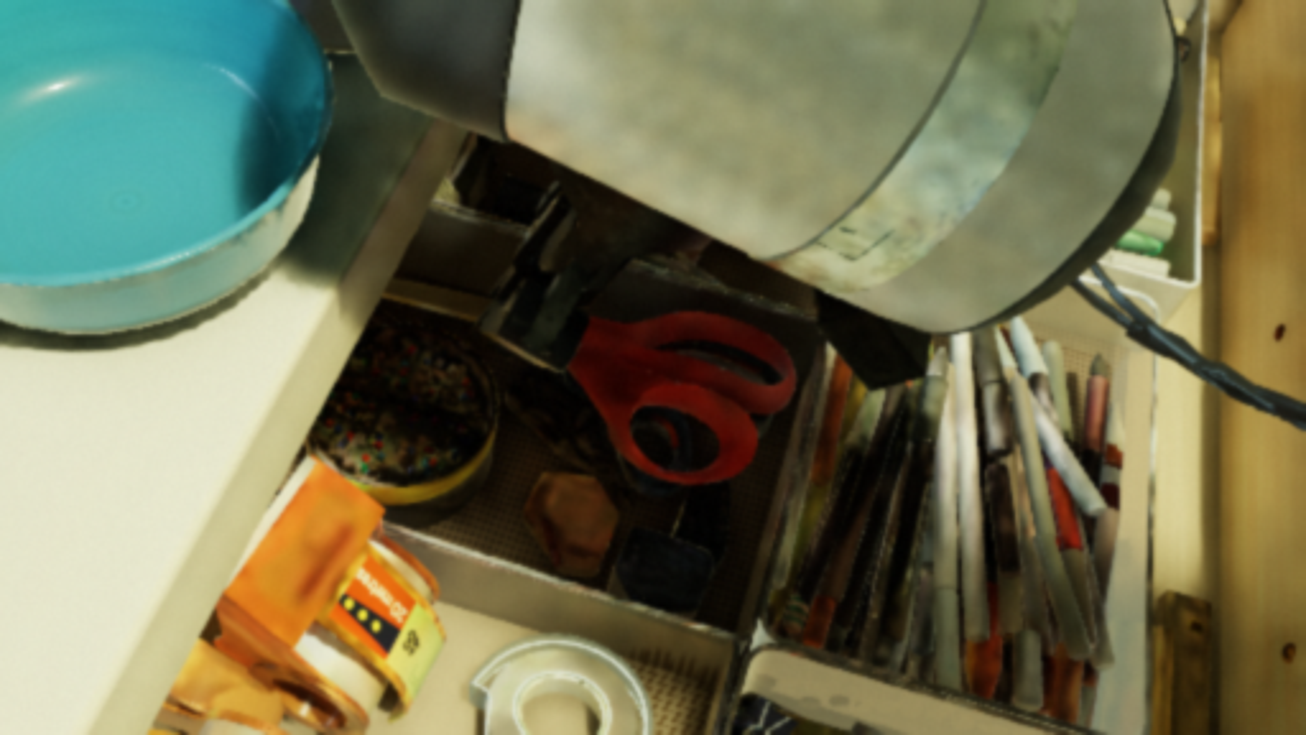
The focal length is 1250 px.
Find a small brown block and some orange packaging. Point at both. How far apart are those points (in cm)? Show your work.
Small brown block: pixel (554, 498), depth ≈ 52.2 cm
Orange packaging: pixel (299, 593), depth ≈ 40.3 cm
Difference in the image plane ≈ 7.5 cm
Depth difference = 52.2 − 40.3 = 11.9 cm
Straight-line distance = √(difference in the image plane² + depth difference²) = √(7.5² + 11.9²) = 14.1 cm
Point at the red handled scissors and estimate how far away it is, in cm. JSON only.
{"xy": [613, 356], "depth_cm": 51.6}
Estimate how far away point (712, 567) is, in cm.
49.3
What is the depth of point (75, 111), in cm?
35.1
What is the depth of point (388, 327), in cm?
53.1
